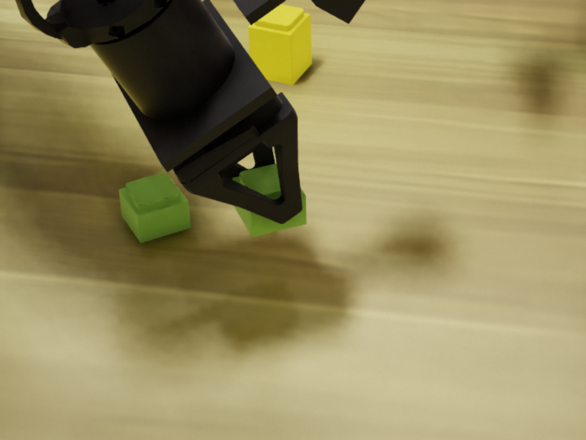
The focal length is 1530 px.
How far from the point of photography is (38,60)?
1.069 meters

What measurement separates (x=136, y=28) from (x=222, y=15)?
39.6cm

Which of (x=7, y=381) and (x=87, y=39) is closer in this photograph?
(x=87, y=39)

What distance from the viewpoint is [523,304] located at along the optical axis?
0.831m

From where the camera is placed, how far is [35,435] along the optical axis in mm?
760

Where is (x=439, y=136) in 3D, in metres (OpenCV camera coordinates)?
(0.093, -0.053, 0.971)

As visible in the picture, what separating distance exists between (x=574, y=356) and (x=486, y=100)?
0.259 m

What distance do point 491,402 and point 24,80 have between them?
43.9 centimetres

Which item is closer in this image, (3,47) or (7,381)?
(7,381)

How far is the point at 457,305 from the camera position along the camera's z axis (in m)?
0.832

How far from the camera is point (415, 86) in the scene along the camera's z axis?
102.3 centimetres

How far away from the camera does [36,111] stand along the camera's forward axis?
3.322 ft

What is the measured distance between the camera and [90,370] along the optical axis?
79.8 centimetres

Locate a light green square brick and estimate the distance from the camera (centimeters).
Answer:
(165, 211), 88.5 centimeters

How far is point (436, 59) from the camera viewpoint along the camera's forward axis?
1.052 meters

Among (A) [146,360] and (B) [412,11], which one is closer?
(A) [146,360]

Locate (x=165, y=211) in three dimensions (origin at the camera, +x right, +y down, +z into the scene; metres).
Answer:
(-0.073, -0.005, 0.884)

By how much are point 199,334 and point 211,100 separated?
0.452ft
